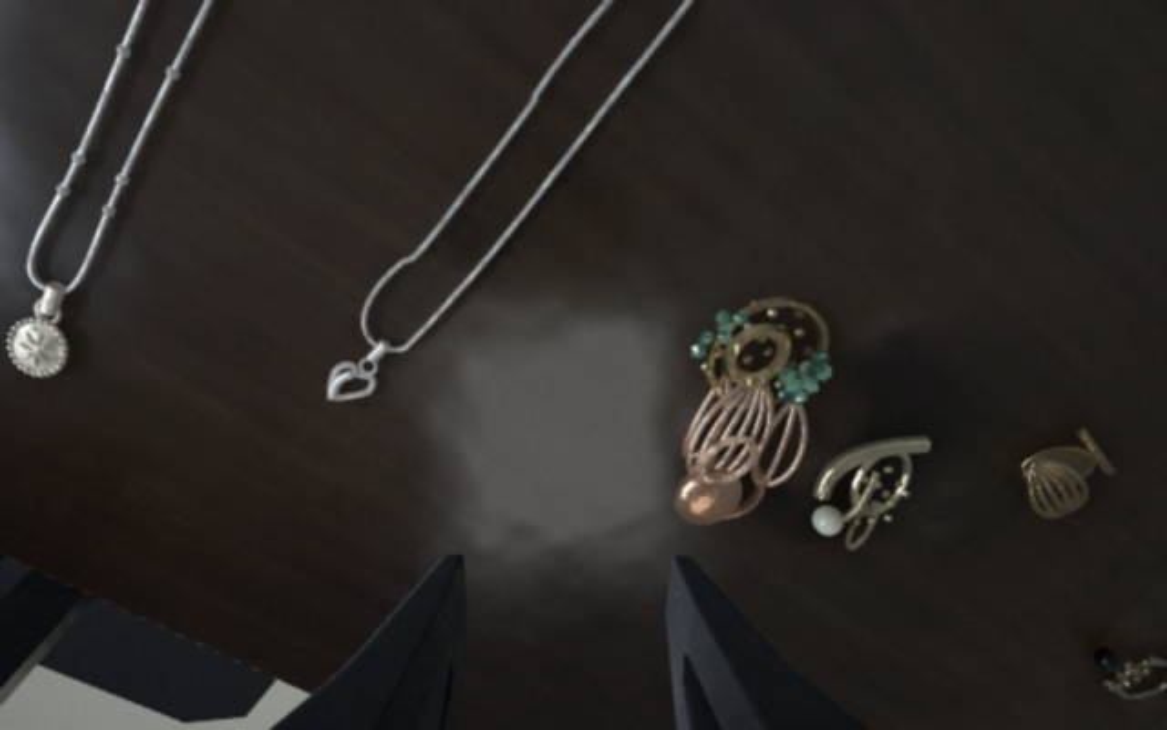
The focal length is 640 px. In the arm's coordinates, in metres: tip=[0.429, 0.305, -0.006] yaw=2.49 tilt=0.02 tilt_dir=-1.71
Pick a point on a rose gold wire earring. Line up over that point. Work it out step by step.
Rose gold wire earring: at (690, 442)
Going straight down, the gripper lands at: (569, 416)
Error right in the image ≈ 0.030 m
Error up in the image ≈ -0.003 m
Image right, in the arm's axes = (cos(yaw), sin(yaw)) = (cos(2.49), sin(2.49)) = (-0.795, 0.606)
Image up, in the arm's axes = (-sin(yaw), cos(yaw)) = (-0.606, -0.795)
Move = error right × image right + error up × image up = 0.030 × (-0.795, 0.606) + (-0.003) × (-0.606, -0.795) = (-0.022, 0.021) m
New position = tip + move = (0.429, 0.305) + (-0.022, 0.021) = (0.407, 0.326) m
Distance to move = √((-0.022)² + 0.021²) = 0.030 m
Lined up already (within 0.02 m)? 0.030 ≥ 0.02, so no
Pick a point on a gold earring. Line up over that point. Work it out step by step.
Gold earring: at (1071, 458)
Going straight down, the gripper lands at: (569, 416)
Error right in the image ≈ 0.127 m
Error up in the image ≈ -0.009 m
Image right, in the arm's axes = (cos(yaw), sin(yaw)) = (cos(2.49), sin(2.49)) = (-0.795, 0.606)
Image up, in the arm's axes = (-sin(yaw), cos(yaw)) = (-0.606, -0.795)
Move = error right × image right + error up × image up = 0.127 × (-0.795, 0.606) + (-0.009) × (-0.606, -0.795) = (-0.096, 0.084) m
New position = tip + move = (0.429, 0.305) + (-0.096, 0.084) = (0.333, 0.389) m
Distance to move = √((-0.096)² + 0.084²) = 0.128 m
Lined up already (within 0.02 m)? 0.128 ≥ 0.02, so no
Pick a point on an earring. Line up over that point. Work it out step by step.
Earring: at (801, 384)
Going straight down, the gripper lands at: (569, 416)
Error right in the image ≈ 0.053 m
Error up in the image ≈ 0.015 m
Image right, in the arm's axes = (cos(yaw), sin(yaw)) = (cos(2.49), sin(2.49)) = (-0.795, 0.606)
Image up, in the arm's axes = (-sin(yaw), cos(yaw)) = (-0.606, -0.795)
Move = error right × image right + error up × image up = 0.053 × (-0.795, 0.606) + 0.015 × (-0.606, -0.795) = (-0.051, 0.020) m
New position = tip + move = (0.429, 0.305) + (-0.051, 0.020) = (0.378, 0.325) m
Distance to move = √((-0.051)² + 0.020²) = 0.055 m
Lined up already (within 0.02 m)? 0.055 ≥ 0.02, so no
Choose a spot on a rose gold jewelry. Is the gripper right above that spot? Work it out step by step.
Rose gold jewelry: at (690, 506)
Going straight down, the gripper lands at: (569, 416)
Error right in the image ≈ 0.031 m
Error up in the image ≈ -0.019 m
Image right, in the arm's axes = (cos(yaw), sin(yaw)) = (cos(2.49), sin(2.49)) = (-0.795, 0.606)
Image up, in the arm's axes = (-sin(yaw), cos(yaw)) = (-0.606, -0.795)
Move = error right × image right + error up × image up = 0.031 × (-0.795, 0.606) + (-0.019) × (-0.606, -0.795) = (-0.013, 0.034) m
New position = tip + move = (0.429, 0.305) + (-0.013, 0.034) = (0.416, 0.339) m
Distance to move = √((-0.013)² + 0.034²) = 0.036 m
Lined up (within 0.02 m)? 0.036 ≥ 0.02, so no
